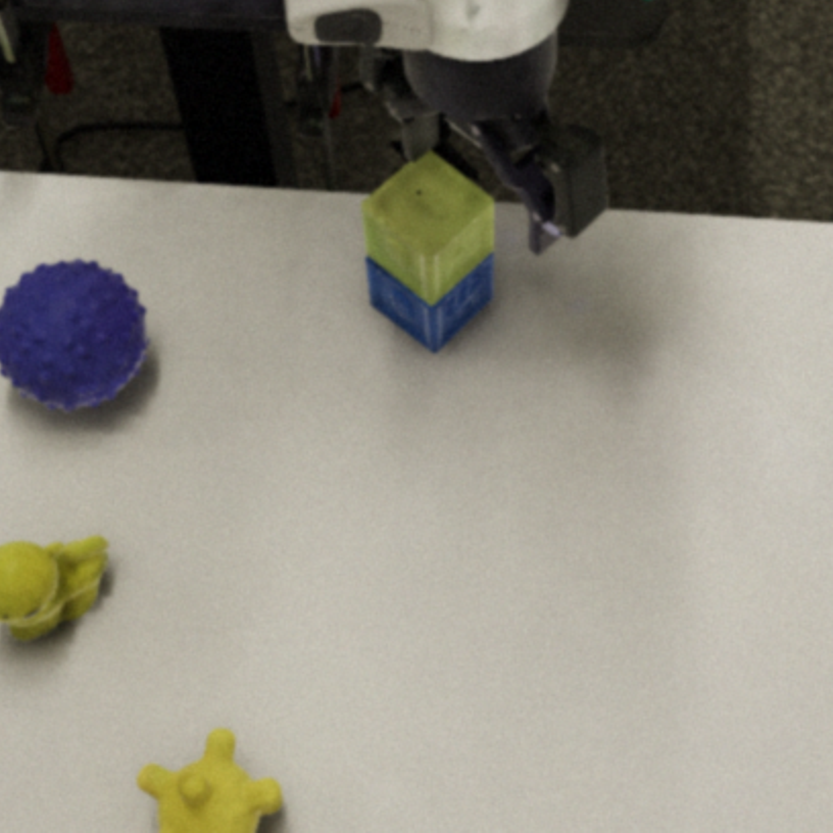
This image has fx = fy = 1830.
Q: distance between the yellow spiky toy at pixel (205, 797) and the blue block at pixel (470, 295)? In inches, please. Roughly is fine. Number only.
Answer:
13
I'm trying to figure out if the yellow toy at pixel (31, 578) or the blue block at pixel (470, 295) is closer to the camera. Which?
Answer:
yellow toy
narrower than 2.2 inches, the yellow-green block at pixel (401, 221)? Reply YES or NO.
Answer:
NO
